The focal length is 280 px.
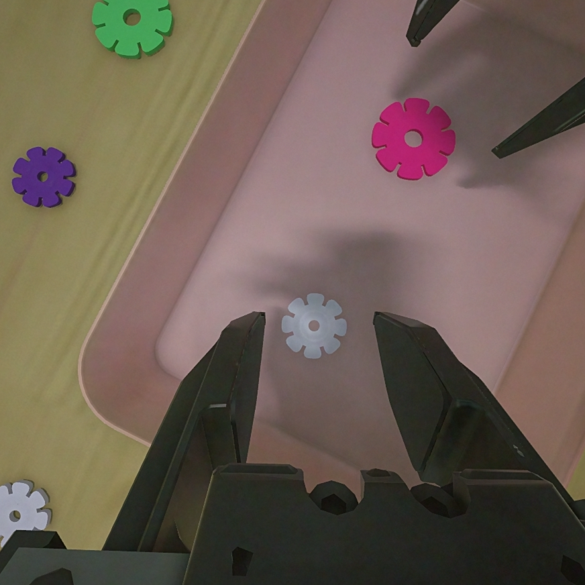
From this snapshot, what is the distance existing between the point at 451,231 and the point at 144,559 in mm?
159

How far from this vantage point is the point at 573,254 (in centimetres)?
13.4

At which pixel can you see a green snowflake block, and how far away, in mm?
(106, 32), 149 mm

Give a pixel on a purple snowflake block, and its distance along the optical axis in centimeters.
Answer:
[19, 186], 14.6 centimeters

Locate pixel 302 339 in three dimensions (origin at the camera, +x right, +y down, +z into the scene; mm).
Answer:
(5, 23, 139)

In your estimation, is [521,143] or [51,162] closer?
[521,143]

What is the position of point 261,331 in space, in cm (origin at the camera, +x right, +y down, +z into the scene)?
(-1.1, 1.4, 10.0)

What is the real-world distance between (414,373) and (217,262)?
105mm

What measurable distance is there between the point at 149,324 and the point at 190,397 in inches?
3.04

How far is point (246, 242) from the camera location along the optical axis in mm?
143

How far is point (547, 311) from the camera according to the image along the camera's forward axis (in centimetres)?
13.3

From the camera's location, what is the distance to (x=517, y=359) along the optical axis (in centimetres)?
13.5

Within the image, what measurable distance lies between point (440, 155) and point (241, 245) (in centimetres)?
11.0

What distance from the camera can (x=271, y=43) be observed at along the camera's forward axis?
12.0cm

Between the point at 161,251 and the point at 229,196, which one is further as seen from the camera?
the point at 229,196

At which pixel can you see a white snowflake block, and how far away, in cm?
(32, 514), 13.9 cm

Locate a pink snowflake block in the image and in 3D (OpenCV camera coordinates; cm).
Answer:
(406,155), at (5.8, -6.9, 14.2)

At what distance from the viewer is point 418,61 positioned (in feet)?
0.48

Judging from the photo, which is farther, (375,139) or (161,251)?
(375,139)

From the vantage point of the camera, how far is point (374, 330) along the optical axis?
14.0cm

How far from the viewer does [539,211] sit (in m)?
0.14
